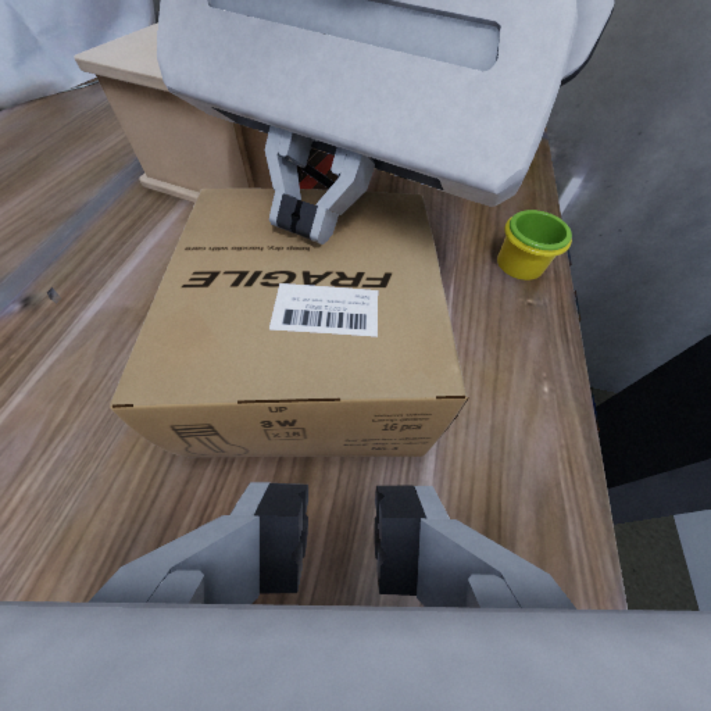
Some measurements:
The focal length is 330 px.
Work out whether the cardboard box @ (247, 292) or the spot at pixel (638, 22) is the more distant one.
Options: the cardboard box @ (247, 292) | the spot at pixel (638, 22)
the spot at pixel (638, 22)
Find the distance between the spot at pixel (614, 109) and the camera.
Options: 38 cm | 58 cm | 24 cm | 16 cm
58 cm
Tell me the distance from the viewpoint to the small cup @ (550, 228).
Options: 103 cm | 29 cm | 55 cm
29 cm
I want to know how far the cardboard box @ (247, 292) is from the small cup @ (550, 228).
Options: 109 cm | 27 cm | 54 cm | 218 cm
27 cm
how far the spot at pixel (638, 22) from the spot at pixel (457, 203)
Options: 47 cm | 71 cm
47 cm
Say the depth of the spot at pixel (443, 22).
Options: 23 cm | 41 cm | 13 cm
13 cm
